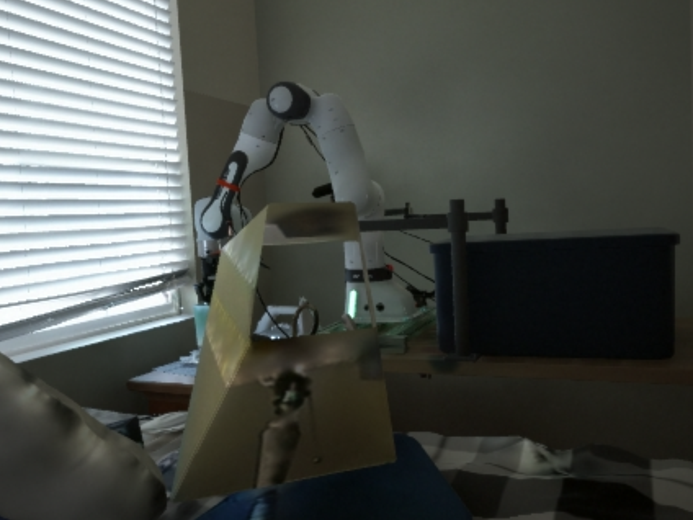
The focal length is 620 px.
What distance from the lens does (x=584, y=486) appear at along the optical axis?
83.0 centimetres

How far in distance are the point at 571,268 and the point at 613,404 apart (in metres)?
1.03

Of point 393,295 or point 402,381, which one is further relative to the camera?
point 402,381

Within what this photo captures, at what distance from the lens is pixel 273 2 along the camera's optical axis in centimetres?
249.8

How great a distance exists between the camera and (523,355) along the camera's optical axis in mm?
1334

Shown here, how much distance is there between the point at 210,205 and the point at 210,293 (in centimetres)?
28.9

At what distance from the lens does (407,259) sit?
7.697 ft

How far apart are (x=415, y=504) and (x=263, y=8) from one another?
223.3cm

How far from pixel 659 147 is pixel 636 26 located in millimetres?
393

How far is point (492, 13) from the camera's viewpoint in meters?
2.14

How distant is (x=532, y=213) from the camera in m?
2.14

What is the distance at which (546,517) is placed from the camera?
2.443 feet

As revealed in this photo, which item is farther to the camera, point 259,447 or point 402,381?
point 402,381

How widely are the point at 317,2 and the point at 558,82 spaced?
98.7 cm

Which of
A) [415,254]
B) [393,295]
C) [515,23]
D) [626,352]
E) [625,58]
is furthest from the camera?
[415,254]

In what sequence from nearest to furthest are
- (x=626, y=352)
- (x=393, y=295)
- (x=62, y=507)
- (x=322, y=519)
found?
(x=62, y=507)
(x=322, y=519)
(x=626, y=352)
(x=393, y=295)

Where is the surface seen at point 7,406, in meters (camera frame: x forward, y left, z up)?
(0.641, 0.350, -0.151)

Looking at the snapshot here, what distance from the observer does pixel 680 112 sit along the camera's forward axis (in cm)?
191.9

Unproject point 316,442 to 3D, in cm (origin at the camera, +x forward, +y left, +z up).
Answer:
(75.8, 3.7, -22.4)

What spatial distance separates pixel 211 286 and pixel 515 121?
3.855ft

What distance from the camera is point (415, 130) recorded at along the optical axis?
2.29 m

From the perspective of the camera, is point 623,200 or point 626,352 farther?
point 623,200

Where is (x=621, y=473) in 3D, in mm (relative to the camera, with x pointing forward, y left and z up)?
(886, -399, -309)
